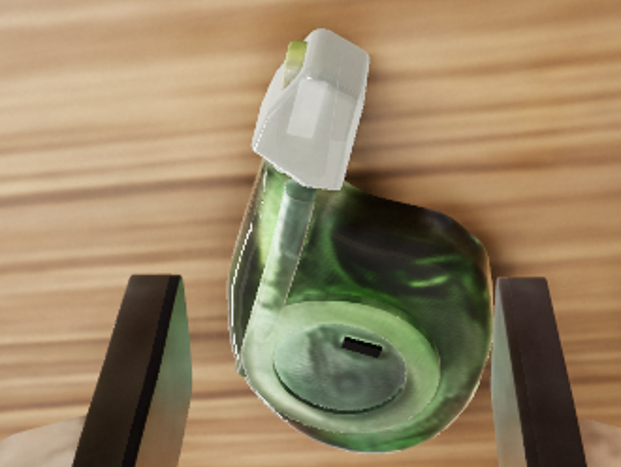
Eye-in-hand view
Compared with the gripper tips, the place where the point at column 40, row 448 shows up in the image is lower.
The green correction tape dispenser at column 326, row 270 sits 0.016 m from the gripper's fingertips.
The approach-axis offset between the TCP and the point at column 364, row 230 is 0.014 m.
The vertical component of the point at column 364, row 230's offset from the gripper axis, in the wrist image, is 0.005 m up.
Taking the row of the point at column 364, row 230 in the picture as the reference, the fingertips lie below it.
